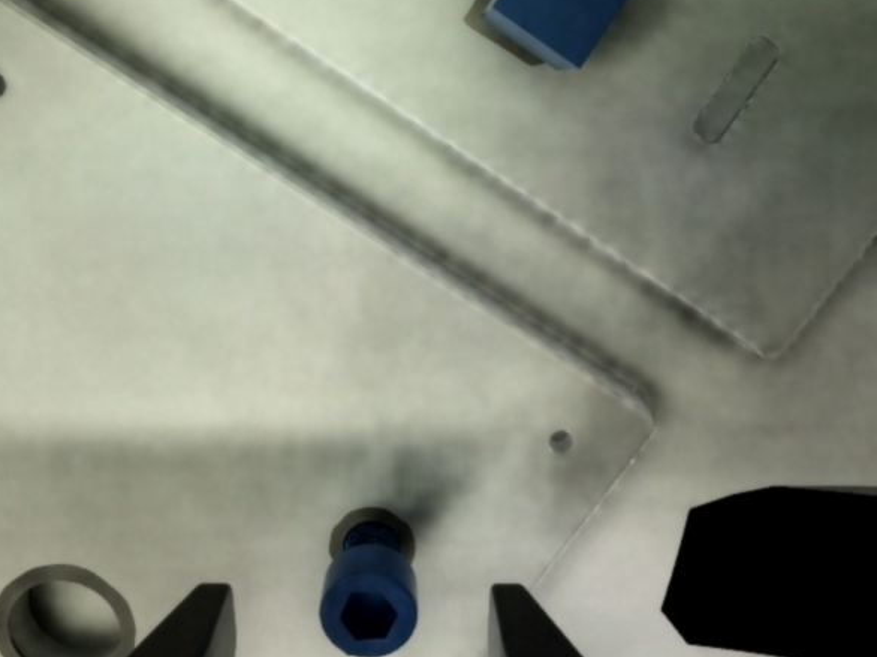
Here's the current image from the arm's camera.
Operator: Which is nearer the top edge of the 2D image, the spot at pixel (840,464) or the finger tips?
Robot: The spot at pixel (840,464)
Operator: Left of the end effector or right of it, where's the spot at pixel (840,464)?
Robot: Right
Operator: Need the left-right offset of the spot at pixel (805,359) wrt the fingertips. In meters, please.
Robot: Right by 0.066 m
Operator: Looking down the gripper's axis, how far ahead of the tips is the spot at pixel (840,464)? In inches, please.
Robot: 1.0 in
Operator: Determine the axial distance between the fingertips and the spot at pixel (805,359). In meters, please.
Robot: 0.029 m
